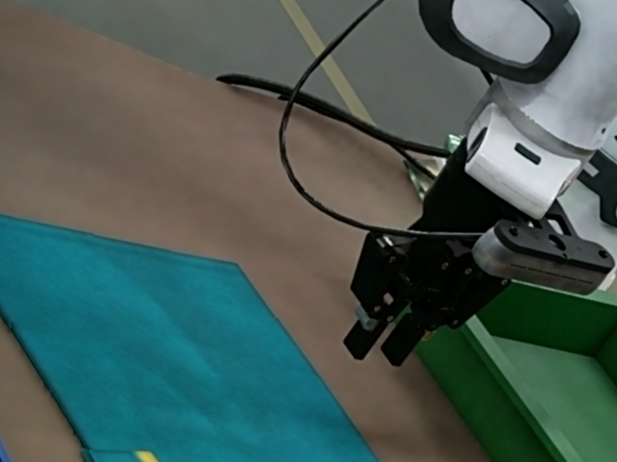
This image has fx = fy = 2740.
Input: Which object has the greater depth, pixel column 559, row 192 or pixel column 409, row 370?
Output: Pixel column 409, row 370.
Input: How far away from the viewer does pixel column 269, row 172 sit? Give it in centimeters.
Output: Approx. 247 centimetres.
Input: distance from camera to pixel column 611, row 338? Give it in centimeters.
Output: Approx. 252 centimetres.
